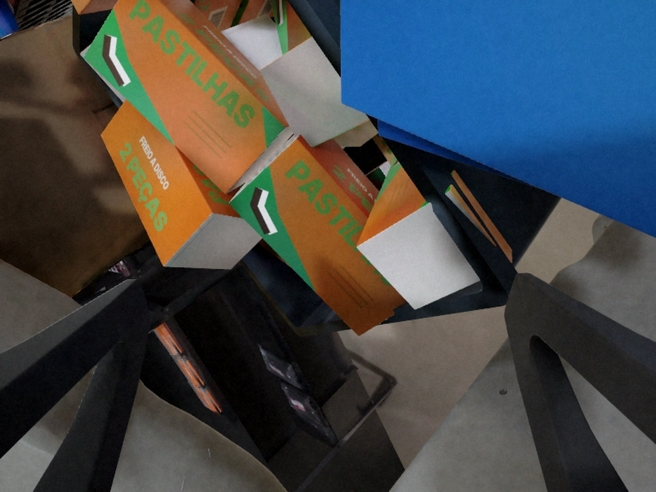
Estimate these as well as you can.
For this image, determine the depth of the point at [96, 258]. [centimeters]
Approximately 45.2 cm
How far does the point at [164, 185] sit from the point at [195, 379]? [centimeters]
Approximately 147.4 cm
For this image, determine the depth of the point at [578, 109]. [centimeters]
Approximately 8.0 cm
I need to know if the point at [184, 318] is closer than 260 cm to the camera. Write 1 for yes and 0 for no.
1
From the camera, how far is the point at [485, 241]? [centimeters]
Approximately 19.2 cm
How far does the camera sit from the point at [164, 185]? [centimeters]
Approximately 25.5 cm
